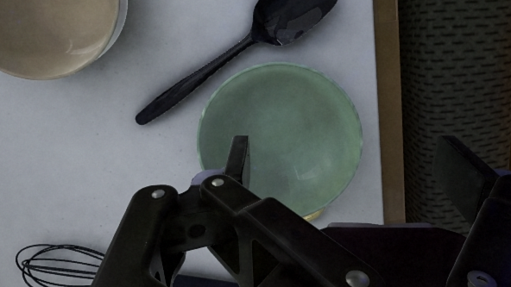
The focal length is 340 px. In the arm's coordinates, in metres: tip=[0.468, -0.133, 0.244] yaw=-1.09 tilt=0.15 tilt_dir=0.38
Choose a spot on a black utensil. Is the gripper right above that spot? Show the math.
Black utensil: at (293, 1)
Where the gripper would land: (303, 86)
Offset right in the picture: about -0.012 m
Offset up in the picture: about 0.084 m
Picture right, in the arm's axes = (cos(yaw), sin(yaw)) = (cos(-1.09), sin(-1.09)) = (0.462, -0.887)
Picture up, in the arm's axes = (-sin(yaw), cos(yaw)) = (0.887, 0.462)
Move = offset right * picture right + offset up * picture up = -0.012 * (0.462, -0.887) + 0.084 * (0.887, 0.462) = (0.069, 0.049) m
Target = tip + move = (0.468, -0.133) + (0.069, 0.049) = (0.537, -0.084) m
Distance to move = sqrt(0.069^2 + 0.049^2) = 0.085 m
Lined up (within 0.02 m)? 0.085 >= 0.02, so no
